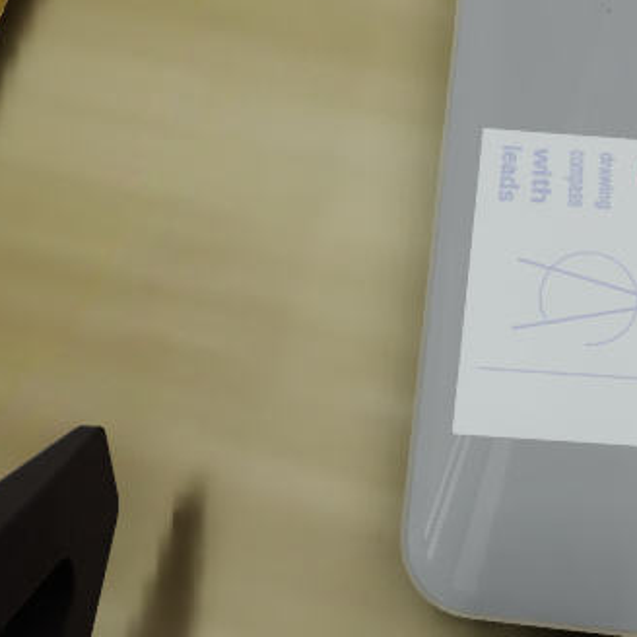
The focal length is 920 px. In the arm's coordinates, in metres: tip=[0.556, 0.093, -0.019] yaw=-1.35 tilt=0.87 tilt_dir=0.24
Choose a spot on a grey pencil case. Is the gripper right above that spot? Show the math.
Grey pencil case: pixel (546, 94)
Spot straight below the gripper: (436, 486)
Error right in the image ≈ 0.016 m
Error up in the image ≈ 0.063 m
Image right, in the arm's axes = (cos(yaw), sin(yaw)) = (cos(-1.35), sin(-1.35)) = (0.219, -0.976)
Image up, in the arm's axes = (-sin(yaw), cos(yaw)) = (0.976, 0.219)
Move = error right × image right + error up × image up = 0.016 × (0.219, -0.976) + 0.063 × (0.976, 0.219) = (0.065, -0.002) m
Goal = tip + move = (0.556, 0.093) + (0.065, -0.002) = (0.621, 0.091) m
Length of the move = √(0.065² + (-0.002)²) = 0.065 m
Lined up (within 0.02 m)? 0.065 ≥ 0.02, so no
